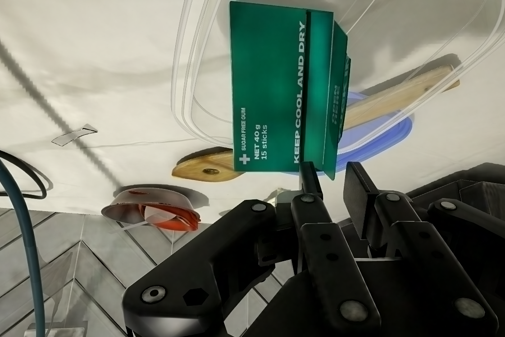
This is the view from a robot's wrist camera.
- The black power cord at pixel (x=7, y=156) within 20 inches of the fingers' ends? Return a boolean.
= true
- Within 2 inches, is the end effector aimed at the wooden spatula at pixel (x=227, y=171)? Return a boolean.
= false
- How does the arm need to move the fingertips, in the gripper frame, to reach the frosted measuring scoop? (in inches) Round it. Leave out the unit. Use signs: + is right and down and forward.
= [-8, 8, 12]
- how much further does the gripper need to advance to be level with the wooden spatula
(in inches) Round it. Leave out the unit.
= 8
- Does the ray from the fingers go within 1.9 inches of the green packet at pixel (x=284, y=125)? Return a boolean.
= true
- What direction, left or right, puts the gripper in line with the point at (x=238, y=99)?
= left
- Looking at the wrist camera feed, what's the up/down separation between the point at (x=304, y=106) and the gripper's pointing line? (in inches) Round it. Leave out the unit. Use signs: + is down.
= -1
